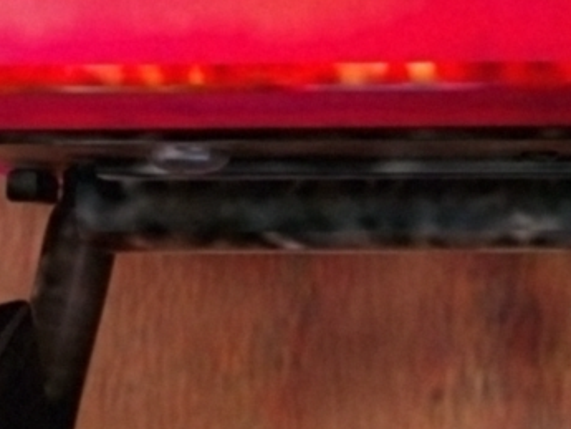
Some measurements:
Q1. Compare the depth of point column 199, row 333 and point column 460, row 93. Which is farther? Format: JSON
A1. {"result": "point column 199, row 333"}

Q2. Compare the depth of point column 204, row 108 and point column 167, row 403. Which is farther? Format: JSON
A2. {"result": "point column 167, row 403"}

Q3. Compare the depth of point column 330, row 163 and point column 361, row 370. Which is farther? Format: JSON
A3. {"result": "point column 361, row 370"}

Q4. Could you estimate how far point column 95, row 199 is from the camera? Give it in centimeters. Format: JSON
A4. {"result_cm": 10.7}

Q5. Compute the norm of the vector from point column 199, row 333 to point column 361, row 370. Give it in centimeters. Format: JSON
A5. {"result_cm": 2.8}

